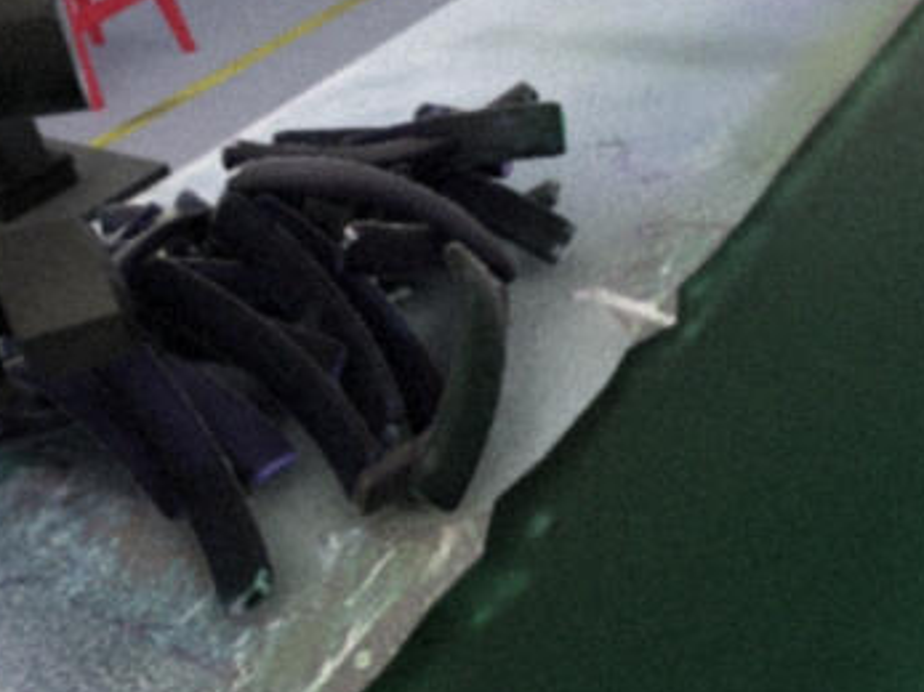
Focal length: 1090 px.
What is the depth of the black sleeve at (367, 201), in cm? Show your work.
Real span: about 12.4 cm
Edge pixels: (247, 162), (505, 247)
Span in the image = sqrt((505 - 247)^2 + (247 - 162)^2) = 272 px
Distance from the camera = focal length * real span / span in the image = 1090 * 12.4 / 272 = 49.7 cm
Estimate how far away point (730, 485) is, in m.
0.454
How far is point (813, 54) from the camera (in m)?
0.743
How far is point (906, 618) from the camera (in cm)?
39.4
